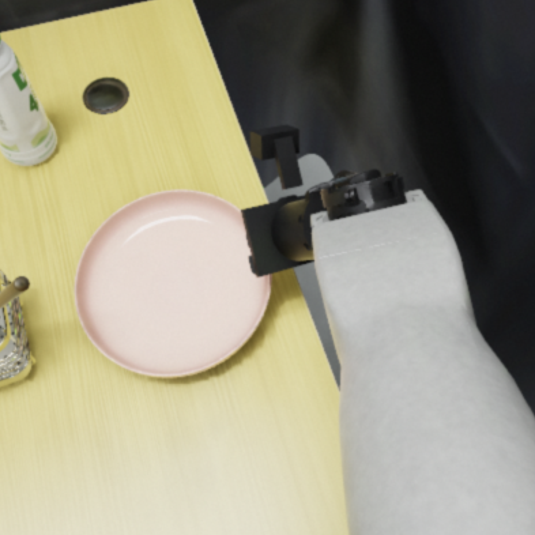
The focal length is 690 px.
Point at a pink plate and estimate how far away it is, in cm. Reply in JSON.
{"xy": [198, 306], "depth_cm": 72.9}
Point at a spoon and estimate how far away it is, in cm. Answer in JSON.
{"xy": [21, 286], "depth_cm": 56.2}
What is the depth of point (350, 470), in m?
0.33
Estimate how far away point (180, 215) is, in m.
0.78
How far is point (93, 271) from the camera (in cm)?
74.5
